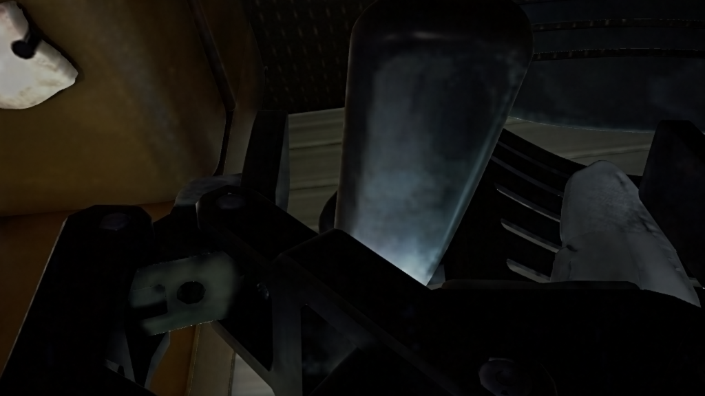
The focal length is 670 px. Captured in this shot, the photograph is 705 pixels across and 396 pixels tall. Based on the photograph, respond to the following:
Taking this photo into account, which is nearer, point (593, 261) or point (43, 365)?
point (43, 365)

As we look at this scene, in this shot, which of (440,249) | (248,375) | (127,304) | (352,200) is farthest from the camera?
(248,375)

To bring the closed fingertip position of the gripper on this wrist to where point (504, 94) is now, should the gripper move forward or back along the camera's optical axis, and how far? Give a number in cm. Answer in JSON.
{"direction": "forward", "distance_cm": 3.2}

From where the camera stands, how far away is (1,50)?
503 mm

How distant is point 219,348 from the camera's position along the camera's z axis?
0.650 metres

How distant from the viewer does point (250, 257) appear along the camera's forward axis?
0.102 metres

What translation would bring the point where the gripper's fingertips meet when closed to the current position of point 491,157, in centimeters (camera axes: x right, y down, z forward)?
(6.1, -0.8, 25.5)

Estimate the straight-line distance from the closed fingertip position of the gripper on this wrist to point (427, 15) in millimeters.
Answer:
35

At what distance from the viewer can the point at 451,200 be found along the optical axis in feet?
0.832

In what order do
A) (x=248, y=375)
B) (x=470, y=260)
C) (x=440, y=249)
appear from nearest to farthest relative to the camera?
(x=440, y=249)
(x=470, y=260)
(x=248, y=375)

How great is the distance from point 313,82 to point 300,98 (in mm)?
42

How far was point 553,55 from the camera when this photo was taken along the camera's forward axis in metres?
1.103

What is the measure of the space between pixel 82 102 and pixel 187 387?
0.263 m

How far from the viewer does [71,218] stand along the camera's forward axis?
0.355ft

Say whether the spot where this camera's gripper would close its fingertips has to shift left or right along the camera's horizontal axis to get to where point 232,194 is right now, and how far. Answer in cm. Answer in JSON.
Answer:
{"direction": "left", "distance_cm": 4.8}

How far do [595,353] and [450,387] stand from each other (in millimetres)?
25

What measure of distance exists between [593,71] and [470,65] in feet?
1.359

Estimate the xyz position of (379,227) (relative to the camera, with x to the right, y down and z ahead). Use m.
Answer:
(0.011, 0.012, 0.270)

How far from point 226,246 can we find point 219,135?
25.64 inches

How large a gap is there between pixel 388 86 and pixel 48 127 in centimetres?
50.0

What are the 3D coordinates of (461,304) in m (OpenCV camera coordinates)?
(0.016, 0.015, 0.097)

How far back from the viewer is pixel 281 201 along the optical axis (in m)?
0.141

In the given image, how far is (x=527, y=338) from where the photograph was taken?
9.1 cm

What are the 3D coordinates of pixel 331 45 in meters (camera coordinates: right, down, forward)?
(-0.034, -0.245, 1.080)

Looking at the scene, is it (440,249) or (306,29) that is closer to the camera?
(440,249)

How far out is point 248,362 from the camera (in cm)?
11.6
